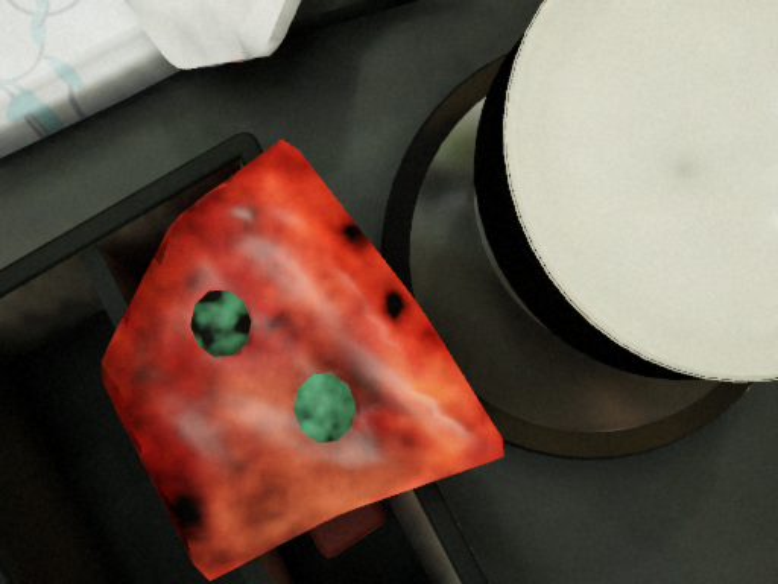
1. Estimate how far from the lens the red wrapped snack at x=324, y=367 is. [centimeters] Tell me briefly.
The camera sees the red wrapped snack at x=324, y=367 at a depth of 17.3 centimetres.
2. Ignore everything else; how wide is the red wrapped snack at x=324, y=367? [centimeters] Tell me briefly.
For the red wrapped snack at x=324, y=367, the width is 6.0 centimetres.
